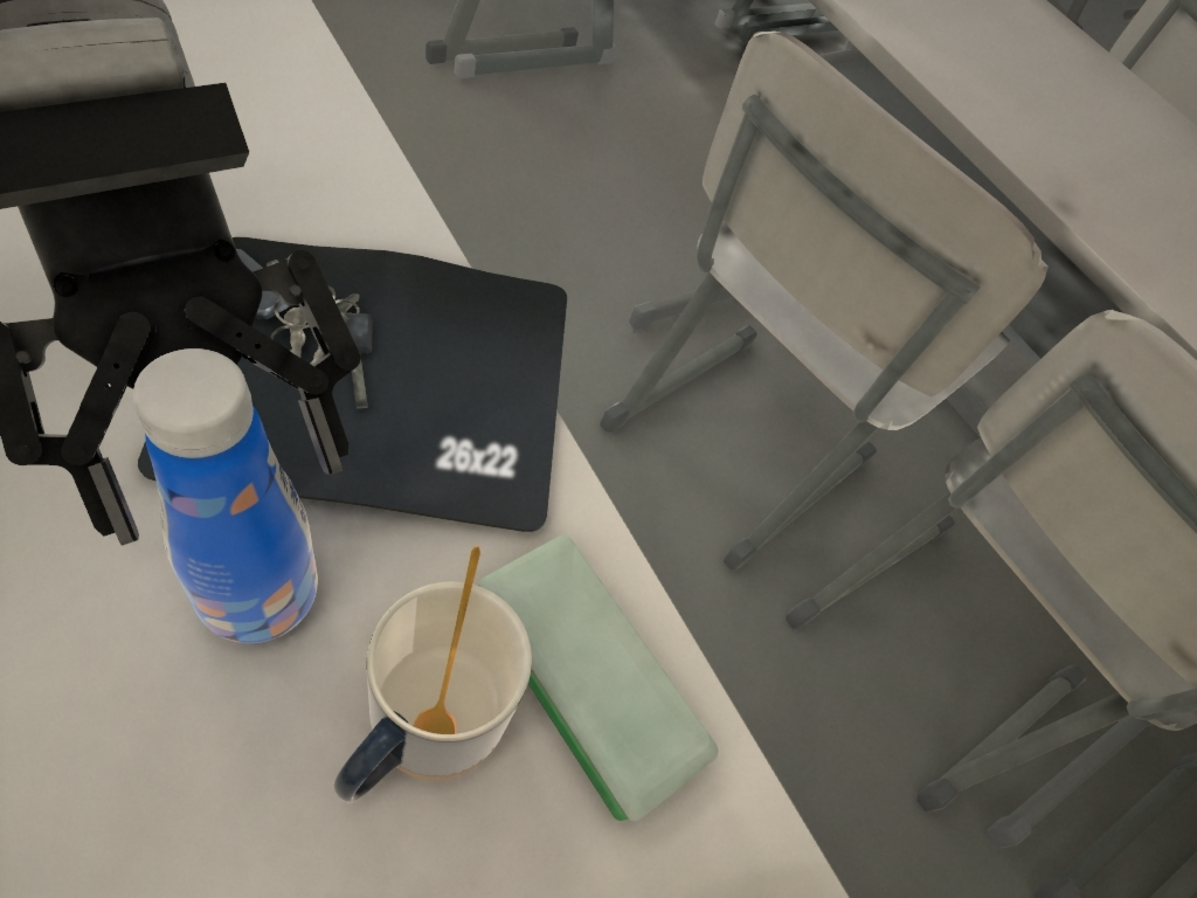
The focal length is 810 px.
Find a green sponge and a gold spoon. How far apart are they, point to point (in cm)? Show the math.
Green sponge: at (585, 702), depth ≈ 46.3 cm
Gold spoon: at (434, 723), depth ≈ 45.2 cm
Difference across the image ≈ 8.4 cm
Depth difference = 46.3 - 45.2 = 1.1 cm
Total distance = √(difference across the image² + depth difference²) = √(8.4² + 1.1²) = 8.5 cm
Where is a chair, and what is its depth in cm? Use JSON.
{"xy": [883, 332], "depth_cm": 102.7}
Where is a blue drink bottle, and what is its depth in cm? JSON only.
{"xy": [233, 572], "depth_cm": 38.7}
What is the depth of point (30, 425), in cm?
33.4
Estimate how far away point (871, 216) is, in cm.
91.7
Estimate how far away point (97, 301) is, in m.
0.34
